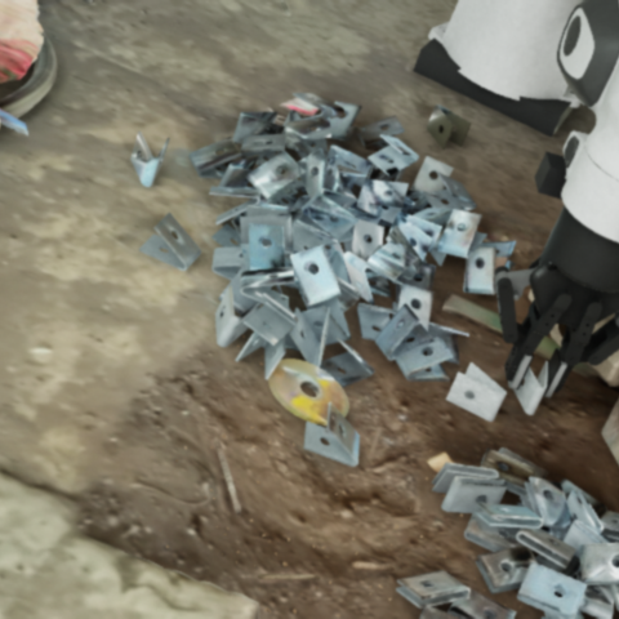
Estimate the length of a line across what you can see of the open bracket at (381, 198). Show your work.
True size: about 4.3 cm
Opposite edges: (359, 192), (403, 204)
Apparent size = sqrt((403 - 359)^2 + (204 - 192)^2) = 46 px
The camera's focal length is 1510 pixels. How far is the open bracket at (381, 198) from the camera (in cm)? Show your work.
Depth = focal length * true size / apparent size = 1510 * 4.3 / 46 = 141.2 cm
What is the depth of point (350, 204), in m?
1.328
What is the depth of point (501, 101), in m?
1.647
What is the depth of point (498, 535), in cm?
109.7
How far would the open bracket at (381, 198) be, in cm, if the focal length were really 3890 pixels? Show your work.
Depth = focal length * true size / apparent size = 3890 * 4.3 / 46 = 363.6 cm
